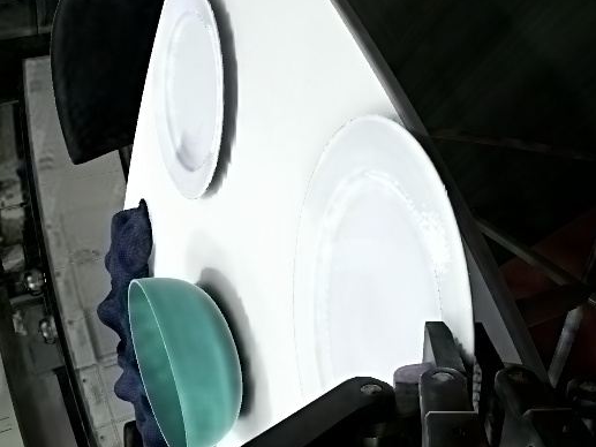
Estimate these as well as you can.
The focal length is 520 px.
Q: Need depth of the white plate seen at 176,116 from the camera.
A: 48.4 cm
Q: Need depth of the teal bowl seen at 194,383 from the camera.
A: 37.8 cm
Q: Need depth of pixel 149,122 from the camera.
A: 58.5 cm
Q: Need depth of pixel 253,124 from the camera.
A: 34.9 cm
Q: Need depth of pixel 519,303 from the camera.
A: 70.3 cm
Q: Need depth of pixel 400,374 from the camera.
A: 13.4 cm
